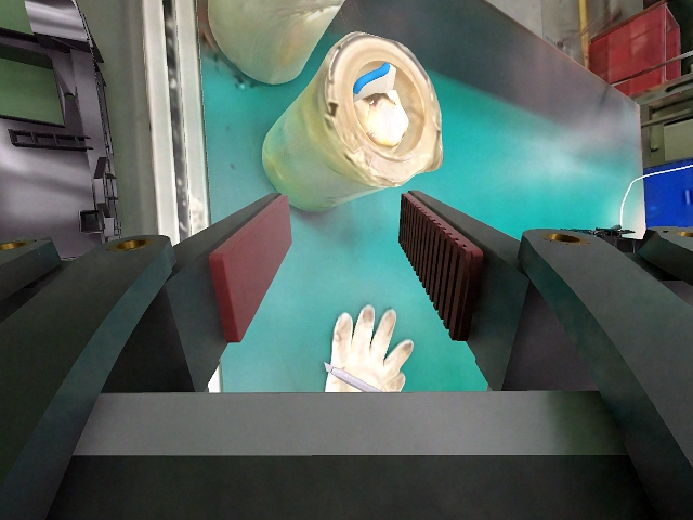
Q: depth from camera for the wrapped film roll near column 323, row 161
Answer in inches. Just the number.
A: 9.4
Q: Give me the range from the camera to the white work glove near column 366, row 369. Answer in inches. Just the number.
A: 15.5
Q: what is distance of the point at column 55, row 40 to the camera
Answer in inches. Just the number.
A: 7.3
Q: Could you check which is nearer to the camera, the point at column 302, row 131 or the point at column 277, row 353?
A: point at column 302, row 131
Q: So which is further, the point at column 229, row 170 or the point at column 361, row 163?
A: point at column 229, row 170
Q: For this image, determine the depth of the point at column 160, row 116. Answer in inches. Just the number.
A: 9.8
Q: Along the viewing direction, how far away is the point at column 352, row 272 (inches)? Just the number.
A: 15.6
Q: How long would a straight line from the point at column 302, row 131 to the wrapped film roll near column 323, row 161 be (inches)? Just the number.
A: 1.3
